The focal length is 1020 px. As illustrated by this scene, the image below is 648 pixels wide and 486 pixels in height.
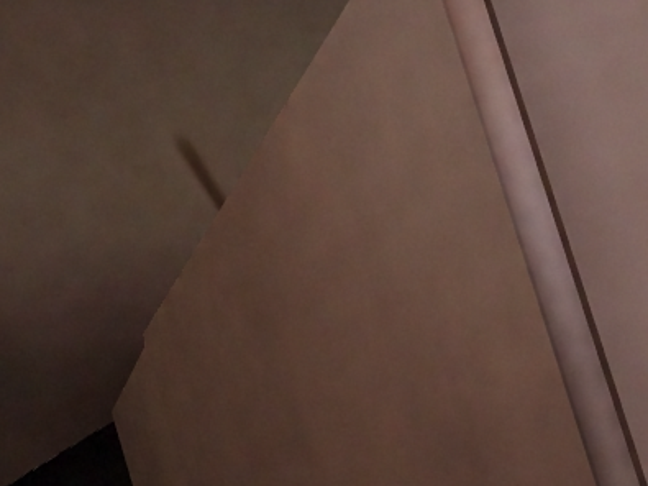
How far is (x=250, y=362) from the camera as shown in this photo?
0.452 ft

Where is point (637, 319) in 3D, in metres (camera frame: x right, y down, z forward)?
(0.022, 0.005, 0.070)

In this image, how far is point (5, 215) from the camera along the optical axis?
11.67 inches

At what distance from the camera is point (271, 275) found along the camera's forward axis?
0.404 ft

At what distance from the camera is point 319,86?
10.1 centimetres

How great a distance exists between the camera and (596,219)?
0.071 m

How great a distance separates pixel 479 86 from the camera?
74mm

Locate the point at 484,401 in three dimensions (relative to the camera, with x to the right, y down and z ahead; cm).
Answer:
(1.3, 1.3, 8.2)

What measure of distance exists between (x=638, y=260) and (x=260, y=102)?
0.885ft

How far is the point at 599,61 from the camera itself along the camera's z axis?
76 mm

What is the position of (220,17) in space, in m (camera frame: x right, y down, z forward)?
(-0.032, -0.071, 0.339)

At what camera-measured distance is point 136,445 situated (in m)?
0.228

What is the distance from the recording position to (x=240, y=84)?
334 millimetres

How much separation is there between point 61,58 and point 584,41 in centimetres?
26.2

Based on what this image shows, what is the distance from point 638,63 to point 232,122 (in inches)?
10.16
